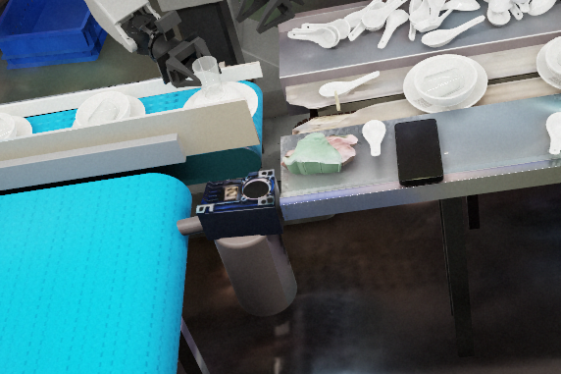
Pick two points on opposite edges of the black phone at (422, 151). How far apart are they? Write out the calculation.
Actual span ≈ 7.7 cm
Endpoints: (396, 155), (440, 149)
Span in pixels = √((440 - 396)² + (155 - 149)²) = 44 px
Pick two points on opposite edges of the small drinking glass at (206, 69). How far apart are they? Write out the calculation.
Actual span ≈ 7.4 cm
Endpoints: (202, 56), (214, 94)
Span in pixels = √((214 - 202)² + (94 - 56)²) = 40 px
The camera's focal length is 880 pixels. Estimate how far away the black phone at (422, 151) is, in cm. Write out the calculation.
Distance = focal length × actual span / span in pixels = 880 × 7.7 / 44 = 154.0 cm
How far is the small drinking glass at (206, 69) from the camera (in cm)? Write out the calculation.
Distance = focal length × actual span / span in pixels = 880 × 7.4 / 40 = 162.8 cm
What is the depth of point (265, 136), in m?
2.613
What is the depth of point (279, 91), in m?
2.588
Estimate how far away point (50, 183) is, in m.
1.759
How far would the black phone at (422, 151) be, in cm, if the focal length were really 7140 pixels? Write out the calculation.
Distance = focal length × actual span / span in pixels = 7140 × 7.7 / 44 = 1249.5 cm
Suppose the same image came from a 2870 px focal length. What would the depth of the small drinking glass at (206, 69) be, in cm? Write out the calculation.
Distance = focal length × actual span / span in pixels = 2870 × 7.4 / 40 = 531.0 cm
